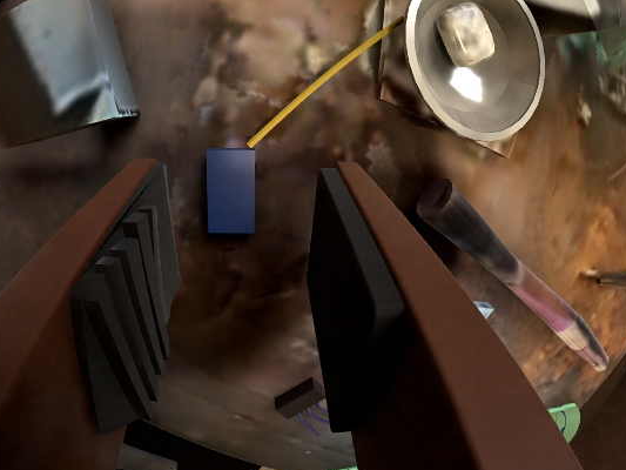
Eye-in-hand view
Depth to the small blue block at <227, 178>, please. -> 0.072 metres.
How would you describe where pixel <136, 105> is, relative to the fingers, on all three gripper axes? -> Left 0.024 metres, up 0.021 metres, forward 0.016 metres.
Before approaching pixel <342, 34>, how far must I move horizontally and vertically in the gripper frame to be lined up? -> Right 0.021 metres, up 0.035 metres.
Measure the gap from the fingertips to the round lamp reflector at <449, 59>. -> 0.058 metres.
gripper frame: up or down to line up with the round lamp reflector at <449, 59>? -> Up.
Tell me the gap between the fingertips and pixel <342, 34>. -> 0.047 metres.
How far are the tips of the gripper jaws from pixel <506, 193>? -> 0.073 metres.
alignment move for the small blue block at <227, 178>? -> Left 0.004 metres, up 0.006 metres.
